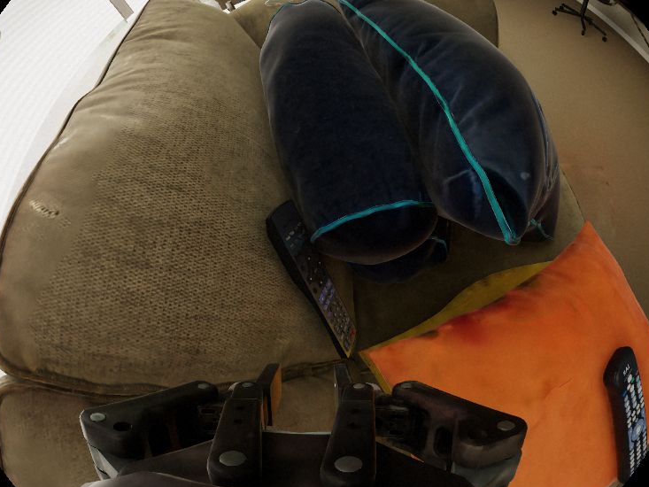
- distance the remote located at (292, 239) and the dark blue cushion located at (303, 66)
- Around 18.3 cm
- Distance from the point at (316, 143) to the point at (194, 352)?
- Around 20.8 cm
- Compared with the dark blue cushion located at (303, 66), is the point at (451, 314) closer to the camera? True or false?
- False
- Next: the point at (88, 390) or the remote located at (292, 239), which is closer to the camera?
- The point at (88, 390)
